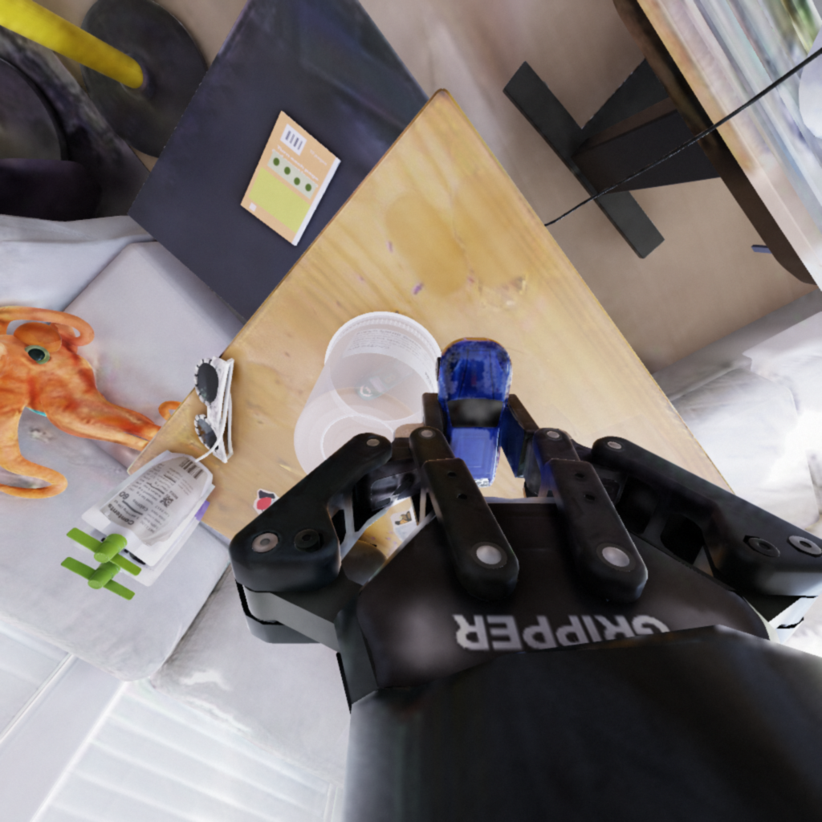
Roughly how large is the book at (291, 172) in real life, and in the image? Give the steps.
Actual span ~ 19.3 cm
Edge pixels: (265, 223), (311, 135)
Span in pixels = sqrt((311 - 265)**2 + (223 - 135)**2) = 99 px
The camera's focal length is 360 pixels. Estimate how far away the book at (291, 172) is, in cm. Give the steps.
Distance from the camera = focal length * actual span / span in pixels = 360 * 19.3 / 99 = 70.2 cm
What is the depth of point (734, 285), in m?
1.16
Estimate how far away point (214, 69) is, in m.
0.66
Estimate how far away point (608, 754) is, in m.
0.03
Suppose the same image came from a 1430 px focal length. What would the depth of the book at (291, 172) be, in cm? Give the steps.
Distance from the camera = focal length * actual span / span in pixels = 1430 * 19.3 / 99 = 278.8 cm
